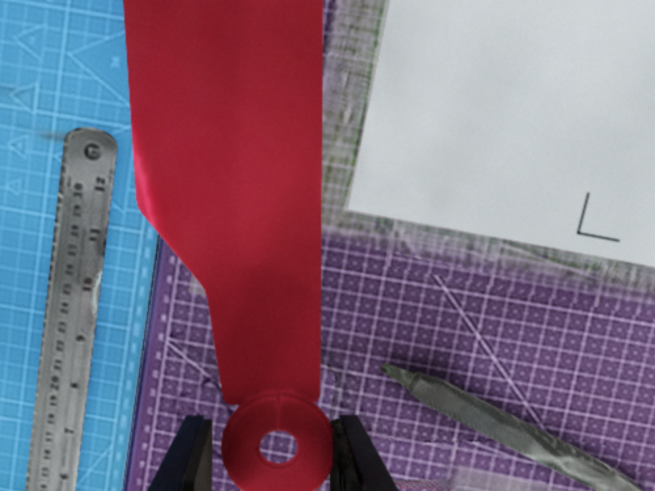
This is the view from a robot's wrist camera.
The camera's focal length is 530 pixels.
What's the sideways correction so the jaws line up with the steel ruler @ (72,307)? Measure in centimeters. Around 9.9 cm left.
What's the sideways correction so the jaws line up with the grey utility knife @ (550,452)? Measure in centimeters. Around 13.4 cm right.
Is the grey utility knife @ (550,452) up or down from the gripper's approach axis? It's down.
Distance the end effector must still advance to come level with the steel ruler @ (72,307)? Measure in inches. 3.0 in along the approach axis.
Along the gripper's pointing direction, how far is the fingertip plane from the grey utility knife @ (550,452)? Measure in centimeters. About 7.2 cm, forward only.
